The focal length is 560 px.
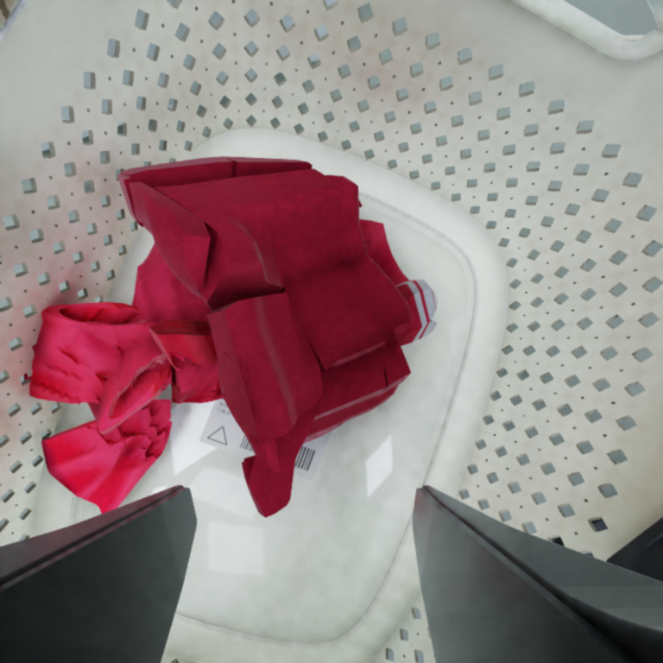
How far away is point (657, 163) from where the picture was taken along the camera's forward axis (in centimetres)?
19.4

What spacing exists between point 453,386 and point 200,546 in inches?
5.80

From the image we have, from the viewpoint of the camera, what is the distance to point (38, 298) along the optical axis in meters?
0.204

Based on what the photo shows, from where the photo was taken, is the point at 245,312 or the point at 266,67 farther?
the point at 266,67

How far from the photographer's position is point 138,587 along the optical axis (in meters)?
0.083

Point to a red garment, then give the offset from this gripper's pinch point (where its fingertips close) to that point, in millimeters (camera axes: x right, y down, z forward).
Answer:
(247, 329), offset (-20, -35, 57)

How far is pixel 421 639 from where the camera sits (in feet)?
0.841

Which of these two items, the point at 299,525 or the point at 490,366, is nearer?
the point at 299,525

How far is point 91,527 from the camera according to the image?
0.239ft

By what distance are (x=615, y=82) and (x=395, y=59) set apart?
7.8cm

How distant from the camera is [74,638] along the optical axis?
0.064 meters

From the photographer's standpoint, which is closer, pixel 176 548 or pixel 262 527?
pixel 176 548

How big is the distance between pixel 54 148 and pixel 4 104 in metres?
0.031

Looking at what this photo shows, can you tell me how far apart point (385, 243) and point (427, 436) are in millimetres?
101

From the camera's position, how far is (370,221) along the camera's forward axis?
0.271m

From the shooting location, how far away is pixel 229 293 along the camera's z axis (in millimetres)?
187

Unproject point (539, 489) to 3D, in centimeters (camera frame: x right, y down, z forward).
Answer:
(8.6, 6.6, 23.1)

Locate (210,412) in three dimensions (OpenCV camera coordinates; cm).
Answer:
(-5.8, 3.8, 26.4)
